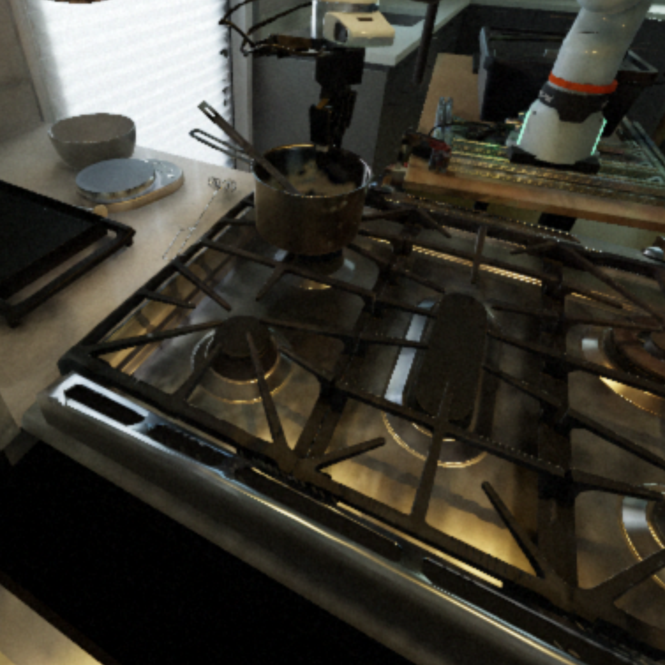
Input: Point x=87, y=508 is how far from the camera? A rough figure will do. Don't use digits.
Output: Fifty-four centimetres
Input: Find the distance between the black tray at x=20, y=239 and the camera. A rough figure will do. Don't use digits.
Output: Sixty-three centimetres
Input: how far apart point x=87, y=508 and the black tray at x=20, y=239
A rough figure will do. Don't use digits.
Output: Forty-one centimetres
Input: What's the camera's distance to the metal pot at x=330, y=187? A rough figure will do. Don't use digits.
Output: Seventy centimetres
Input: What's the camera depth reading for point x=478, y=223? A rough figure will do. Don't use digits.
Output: Seventy-four centimetres
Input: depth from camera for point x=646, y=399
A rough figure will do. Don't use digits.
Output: Sixty-one centimetres
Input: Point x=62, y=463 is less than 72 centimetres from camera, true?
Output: Yes
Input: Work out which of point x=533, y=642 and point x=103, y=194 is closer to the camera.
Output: Point x=533, y=642
